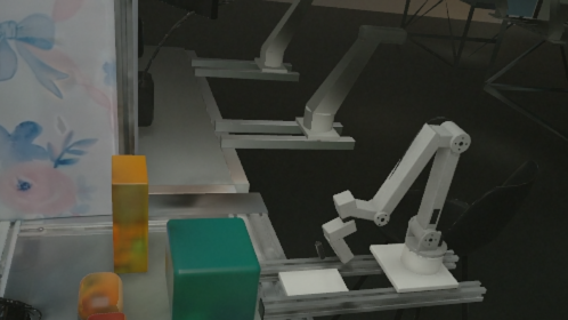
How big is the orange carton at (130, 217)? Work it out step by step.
Real span ≈ 21.5 cm
Endpoints: (130, 155), (130, 273)
Apparent span = 273 − 155 = 118 px
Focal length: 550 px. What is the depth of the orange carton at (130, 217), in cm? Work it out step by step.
Depth = focal length × real span ÷ apparent span = 550 × 21.5 ÷ 118 = 100.2 cm
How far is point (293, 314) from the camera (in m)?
0.981
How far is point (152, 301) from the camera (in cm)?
97.3
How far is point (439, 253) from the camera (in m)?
1.053
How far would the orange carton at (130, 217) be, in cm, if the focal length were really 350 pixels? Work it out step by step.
Depth = focal length × real span ÷ apparent span = 350 × 21.5 ÷ 118 = 63.8 cm
